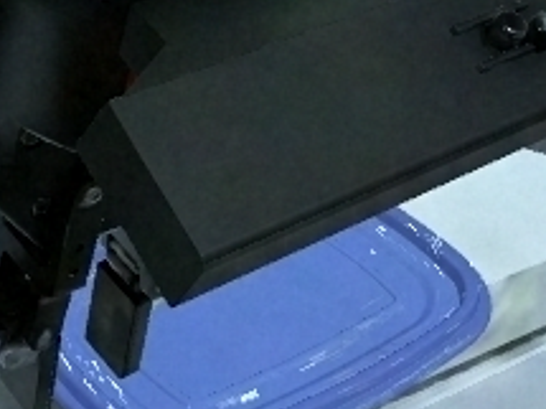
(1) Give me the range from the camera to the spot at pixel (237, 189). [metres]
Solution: 0.284m
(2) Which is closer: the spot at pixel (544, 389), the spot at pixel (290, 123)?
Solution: the spot at pixel (290, 123)
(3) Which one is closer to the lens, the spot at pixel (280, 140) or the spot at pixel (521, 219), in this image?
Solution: the spot at pixel (280, 140)
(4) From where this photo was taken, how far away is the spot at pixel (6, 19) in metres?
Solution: 0.343m
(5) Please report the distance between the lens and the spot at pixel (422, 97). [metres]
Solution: 0.315m
